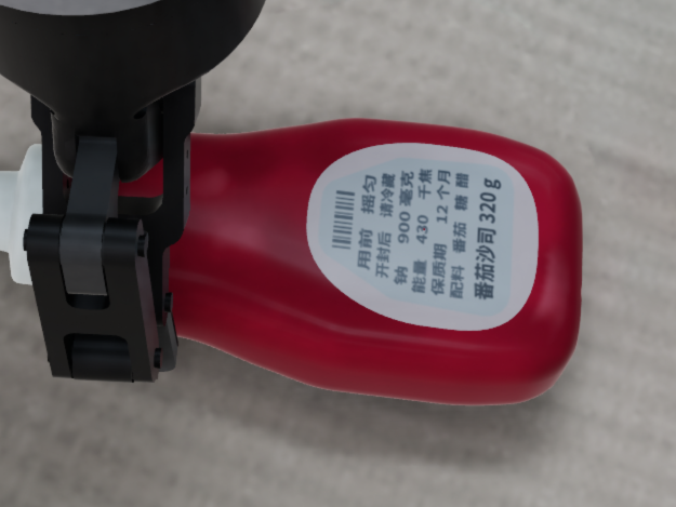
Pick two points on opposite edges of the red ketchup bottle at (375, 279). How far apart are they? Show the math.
Actual size ≈ 7.8 cm
Endpoints: (363, 394), (393, 120)
Apparent size = sqrt((393 - 363)^2 + (394 - 120)^2) = 276 px
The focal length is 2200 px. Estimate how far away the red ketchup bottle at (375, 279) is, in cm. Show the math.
Distance = focal length * actual size / apparent size = 2200 * 7.8 / 276 = 62.2 cm
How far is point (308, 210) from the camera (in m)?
0.605
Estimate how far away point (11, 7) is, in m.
0.445
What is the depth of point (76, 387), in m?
0.614
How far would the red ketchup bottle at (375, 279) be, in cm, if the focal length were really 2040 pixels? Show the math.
Distance = focal length * actual size / apparent size = 2040 * 7.8 / 276 = 57.7 cm
